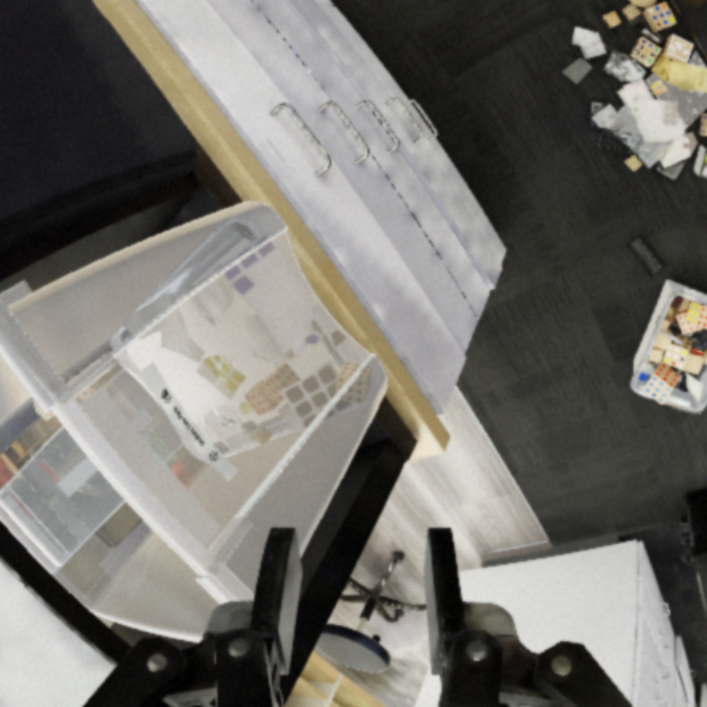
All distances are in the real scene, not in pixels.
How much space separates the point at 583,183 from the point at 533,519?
125.9 centimetres

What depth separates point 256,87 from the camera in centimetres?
55.0

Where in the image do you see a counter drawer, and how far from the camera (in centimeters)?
(283, 67), 63.6 centimeters

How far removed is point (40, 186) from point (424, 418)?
457 mm

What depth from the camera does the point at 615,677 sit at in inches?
41.07

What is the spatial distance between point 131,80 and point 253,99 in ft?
0.602

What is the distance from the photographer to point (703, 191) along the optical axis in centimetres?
93.1

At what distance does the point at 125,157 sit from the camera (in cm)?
35.0

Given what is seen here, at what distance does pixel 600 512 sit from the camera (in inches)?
60.76

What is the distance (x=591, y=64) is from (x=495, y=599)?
1.844 meters

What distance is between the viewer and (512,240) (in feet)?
4.038

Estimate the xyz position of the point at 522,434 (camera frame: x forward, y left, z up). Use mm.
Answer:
(1525, -573, -267)

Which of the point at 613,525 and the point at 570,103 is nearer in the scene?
the point at 570,103

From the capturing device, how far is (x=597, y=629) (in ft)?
4.066

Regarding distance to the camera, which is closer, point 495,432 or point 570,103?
point 570,103

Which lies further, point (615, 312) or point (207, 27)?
point (615, 312)

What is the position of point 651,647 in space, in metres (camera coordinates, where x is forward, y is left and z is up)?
(1.190, -1.041, -0.990)

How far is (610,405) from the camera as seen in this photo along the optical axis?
1.334m
